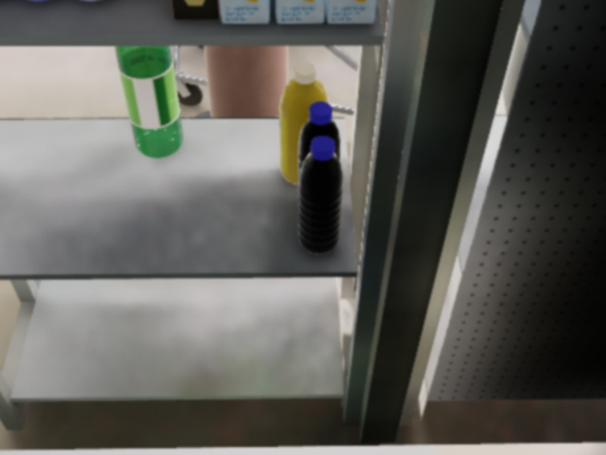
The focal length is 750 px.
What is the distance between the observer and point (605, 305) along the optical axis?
1169 millimetres

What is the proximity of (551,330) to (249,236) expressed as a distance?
513 mm

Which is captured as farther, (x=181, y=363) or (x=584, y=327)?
(x=181, y=363)

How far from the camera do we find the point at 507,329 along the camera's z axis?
1215 mm

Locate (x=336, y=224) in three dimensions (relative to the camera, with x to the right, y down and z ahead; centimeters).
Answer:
(4.8, -0.4, 108.2)

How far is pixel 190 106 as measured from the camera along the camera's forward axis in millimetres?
2058

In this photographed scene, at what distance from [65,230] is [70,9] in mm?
425

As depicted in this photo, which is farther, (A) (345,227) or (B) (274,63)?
(B) (274,63)

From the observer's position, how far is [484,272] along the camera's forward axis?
1098mm

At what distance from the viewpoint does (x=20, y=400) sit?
1.372 metres

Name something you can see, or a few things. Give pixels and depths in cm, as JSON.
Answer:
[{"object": "dark bottle", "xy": [324, 227], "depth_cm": 106.8}, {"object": "green bottle", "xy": [148, 92], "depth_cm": 113.6}]

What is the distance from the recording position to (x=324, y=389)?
1.387 m

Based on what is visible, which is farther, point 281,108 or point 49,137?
point 49,137

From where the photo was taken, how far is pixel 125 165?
1.237m

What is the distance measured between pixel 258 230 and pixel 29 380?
0.572 m

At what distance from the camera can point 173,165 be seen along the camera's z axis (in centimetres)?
123.8

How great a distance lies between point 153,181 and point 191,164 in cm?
7.0

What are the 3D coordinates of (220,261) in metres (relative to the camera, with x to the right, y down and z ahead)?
(-0.122, 0.051, 1.109)
